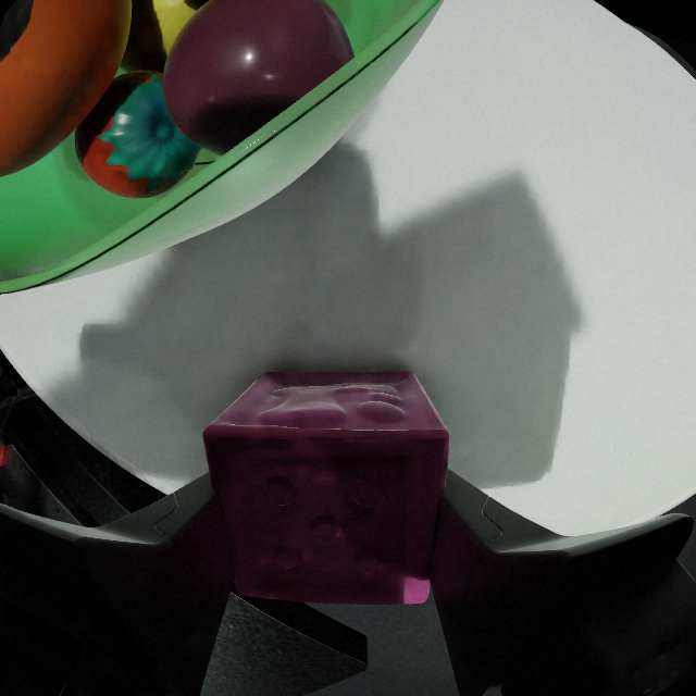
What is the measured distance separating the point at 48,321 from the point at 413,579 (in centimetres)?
17.6

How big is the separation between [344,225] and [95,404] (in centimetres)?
12.9

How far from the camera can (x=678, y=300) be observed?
0.116 metres

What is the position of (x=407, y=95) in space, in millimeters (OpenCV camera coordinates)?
(22, -92, 107)

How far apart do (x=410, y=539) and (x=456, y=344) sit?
0.069m

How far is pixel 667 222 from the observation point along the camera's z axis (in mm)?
110

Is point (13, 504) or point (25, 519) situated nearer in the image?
point (25, 519)

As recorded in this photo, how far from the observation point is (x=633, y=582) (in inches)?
1.25

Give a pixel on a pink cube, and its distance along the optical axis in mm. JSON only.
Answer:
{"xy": [295, 507], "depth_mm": 78}

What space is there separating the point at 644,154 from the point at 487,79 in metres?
0.081

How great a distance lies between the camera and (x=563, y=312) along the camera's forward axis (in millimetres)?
119

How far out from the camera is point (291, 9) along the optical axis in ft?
0.166

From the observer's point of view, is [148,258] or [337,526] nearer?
[337,526]

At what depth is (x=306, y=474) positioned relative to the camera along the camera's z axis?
0.076 m

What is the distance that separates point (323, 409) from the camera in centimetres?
8.4

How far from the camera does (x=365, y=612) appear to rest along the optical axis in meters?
1.420

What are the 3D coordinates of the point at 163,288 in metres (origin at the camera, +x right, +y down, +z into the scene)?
(-0.069, -0.022, 0.121)

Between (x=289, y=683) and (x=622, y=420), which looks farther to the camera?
(x=289, y=683)
